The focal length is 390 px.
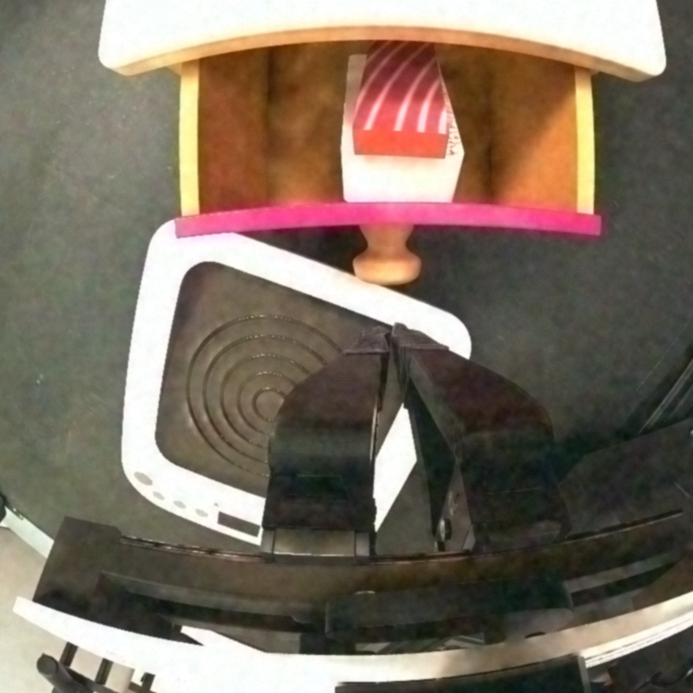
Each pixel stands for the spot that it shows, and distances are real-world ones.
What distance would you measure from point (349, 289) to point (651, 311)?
0.19 metres

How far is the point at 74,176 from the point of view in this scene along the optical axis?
180 mm

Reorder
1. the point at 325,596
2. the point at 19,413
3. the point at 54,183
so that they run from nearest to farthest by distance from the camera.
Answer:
the point at 325,596 < the point at 54,183 < the point at 19,413

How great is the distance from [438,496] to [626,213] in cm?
19.0

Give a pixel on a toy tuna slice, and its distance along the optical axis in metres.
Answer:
(410, 119), 0.092 metres

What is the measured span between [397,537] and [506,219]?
23.0 centimetres

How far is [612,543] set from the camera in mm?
54

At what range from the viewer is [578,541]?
0.06m

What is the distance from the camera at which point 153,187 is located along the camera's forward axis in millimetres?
182

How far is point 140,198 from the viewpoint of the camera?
184 millimetres

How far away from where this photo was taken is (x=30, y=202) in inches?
7.27

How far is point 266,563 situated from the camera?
0.06m

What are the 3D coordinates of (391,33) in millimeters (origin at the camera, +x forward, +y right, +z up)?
(71, 9, 72)

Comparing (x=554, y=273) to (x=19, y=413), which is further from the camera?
(x=19, y=413)

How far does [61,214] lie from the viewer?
0.615ft

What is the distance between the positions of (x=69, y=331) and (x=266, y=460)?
6.10 inches

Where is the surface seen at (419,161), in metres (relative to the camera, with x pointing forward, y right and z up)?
(0.106, 0.021, 0.054)

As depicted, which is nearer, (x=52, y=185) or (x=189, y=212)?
(x=189, y=212)
